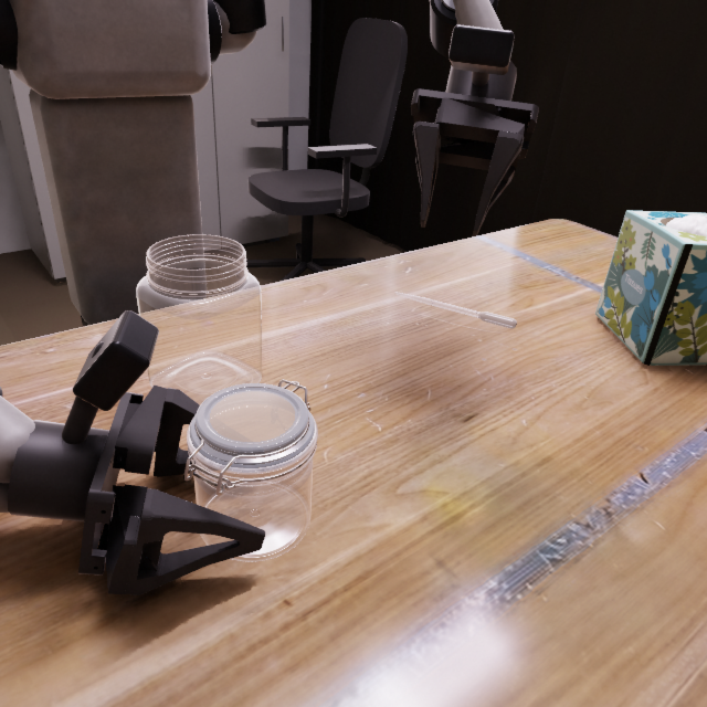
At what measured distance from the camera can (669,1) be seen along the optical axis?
187.2cm

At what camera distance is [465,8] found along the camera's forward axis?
1.586 ft

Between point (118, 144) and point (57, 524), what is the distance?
452mm

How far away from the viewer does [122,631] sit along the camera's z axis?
33.2 cm

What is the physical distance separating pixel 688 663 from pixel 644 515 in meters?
0.116

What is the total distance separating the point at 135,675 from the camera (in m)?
0.311

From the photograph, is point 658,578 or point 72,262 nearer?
point 658,578

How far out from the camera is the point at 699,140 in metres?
1.927

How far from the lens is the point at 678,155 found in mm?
1983

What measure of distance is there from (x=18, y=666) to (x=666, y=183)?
2269 millimetres

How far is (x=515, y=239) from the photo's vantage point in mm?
940

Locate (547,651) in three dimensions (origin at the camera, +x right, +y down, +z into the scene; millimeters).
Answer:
(111, 171, 337)

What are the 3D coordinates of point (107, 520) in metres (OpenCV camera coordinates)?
(-0.134, 0.091, 0.321)

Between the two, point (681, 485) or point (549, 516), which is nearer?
point (549, 516)

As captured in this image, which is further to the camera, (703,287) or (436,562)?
(703,287)

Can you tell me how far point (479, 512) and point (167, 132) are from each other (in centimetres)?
55.6

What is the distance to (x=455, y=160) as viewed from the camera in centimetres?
52.8
